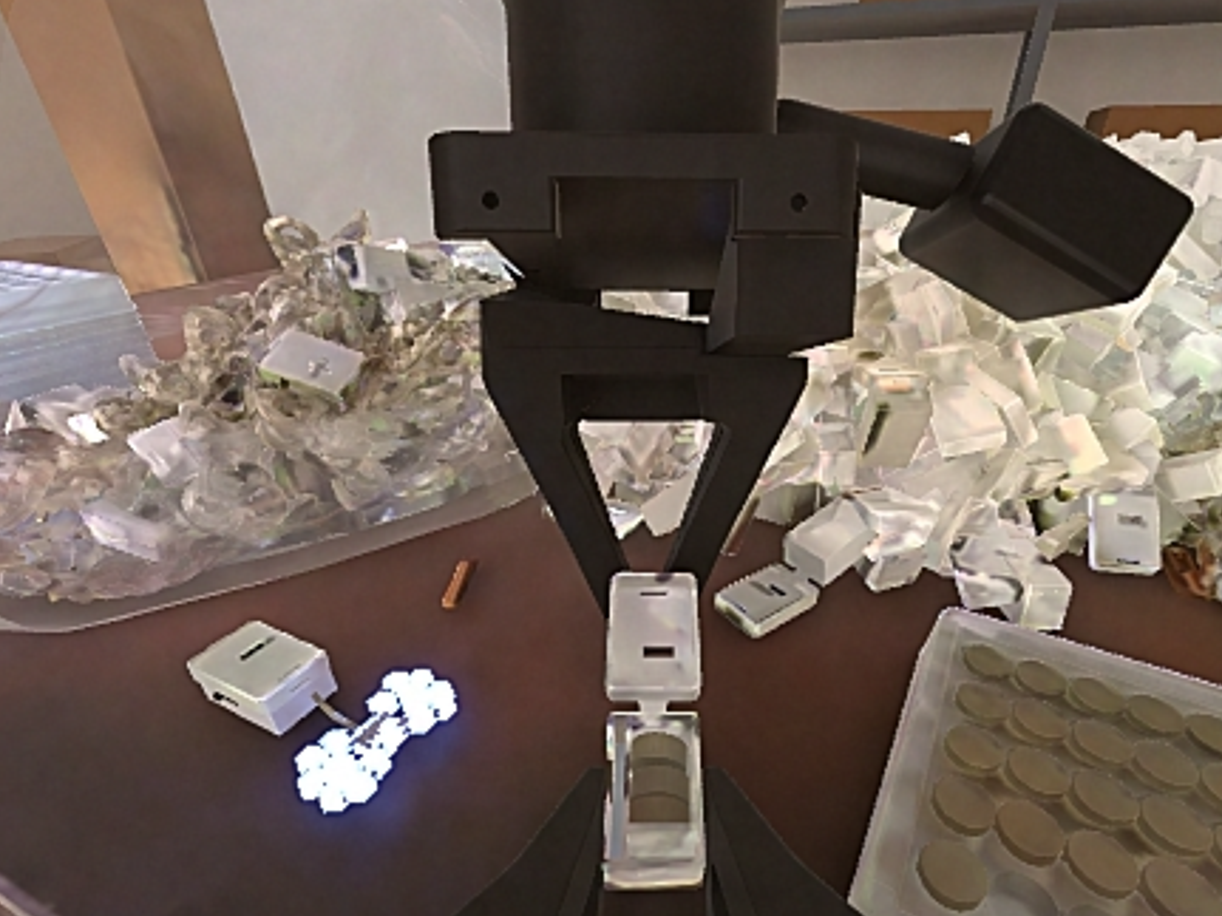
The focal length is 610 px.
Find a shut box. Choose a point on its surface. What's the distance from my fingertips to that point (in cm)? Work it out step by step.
Where the fingertips would meet: pixel (655, 797), depth ≈ 10.6 cm
Shut box: pixel (293, 355), depth ≈ 19.9 cm
Forward = object depth - fingertip depth = 19.9 - 10.6 = 9.3 cm
Right of the fingertips ≈ -11.8 cm
Down from the fingertips ≈ -10.2 cm
Straight-line distance = sqrt(forward^2 + right^2 + down^2) = sqrt(9.3^2 + (-11.8)^2 + (-10.2)^2) = 18.2 cm
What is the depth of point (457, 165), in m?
0.09
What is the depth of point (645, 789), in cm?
10.7
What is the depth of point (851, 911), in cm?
6.1
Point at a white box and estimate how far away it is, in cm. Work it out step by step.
Pixel: (630, 852)
Opposite edges: (654, 572), (654, 889)
Apparent size = 889 - 572 = 317 px
Physical size ≈ 6.1 cm
Distance from the camera = focal length * physical size / apparent size = 610 * 6.1 / 317 = 11.7 cm
